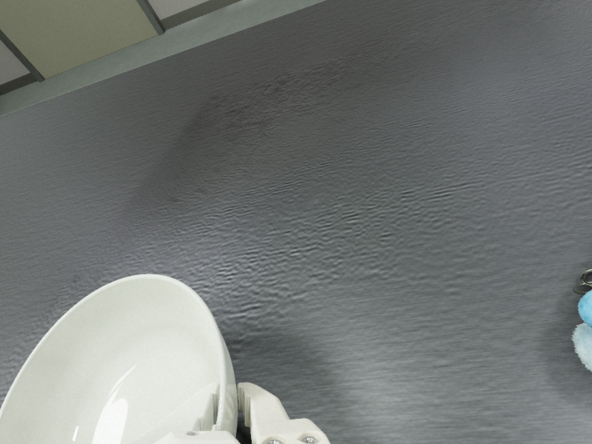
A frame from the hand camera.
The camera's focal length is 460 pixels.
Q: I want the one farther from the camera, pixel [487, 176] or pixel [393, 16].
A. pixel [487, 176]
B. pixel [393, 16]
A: B.
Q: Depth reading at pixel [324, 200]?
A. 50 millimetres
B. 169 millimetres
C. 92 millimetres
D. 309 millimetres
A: D.
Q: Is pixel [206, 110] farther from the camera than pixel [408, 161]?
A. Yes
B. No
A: A.
